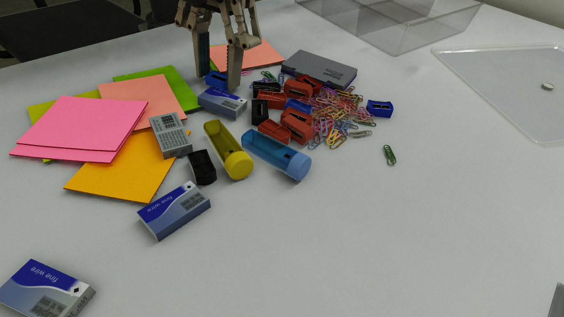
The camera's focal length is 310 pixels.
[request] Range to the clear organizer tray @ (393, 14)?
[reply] The camera is 0.575 m from the clear organizer tray @ (393, 14).
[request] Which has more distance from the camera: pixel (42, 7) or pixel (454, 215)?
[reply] The more distant is pixel (42, 7).
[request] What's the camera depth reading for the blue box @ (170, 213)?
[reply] I'd say 0.256 m.
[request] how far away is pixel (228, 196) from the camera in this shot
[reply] It's 0.288 m away.
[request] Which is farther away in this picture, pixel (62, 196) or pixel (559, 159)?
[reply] Pixel (559, 159) is deeper.
